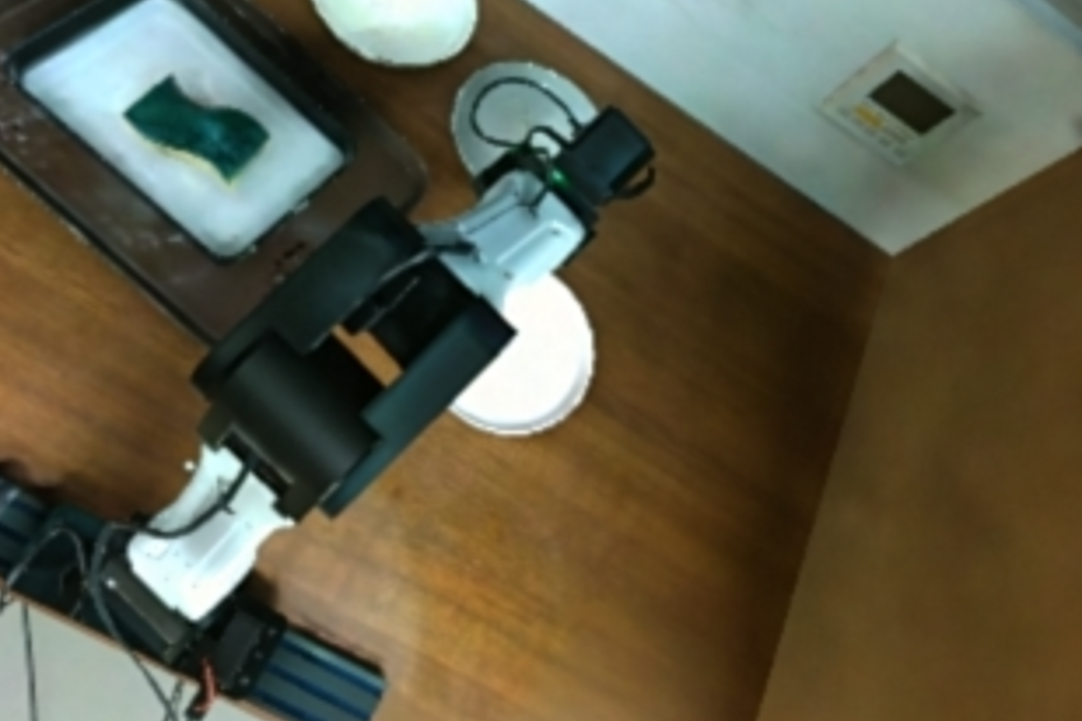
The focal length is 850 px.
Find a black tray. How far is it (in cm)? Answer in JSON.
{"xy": [162, 36], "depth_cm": 83.3}
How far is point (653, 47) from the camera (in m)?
1.021
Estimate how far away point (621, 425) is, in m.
0.902
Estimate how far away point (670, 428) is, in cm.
92.3
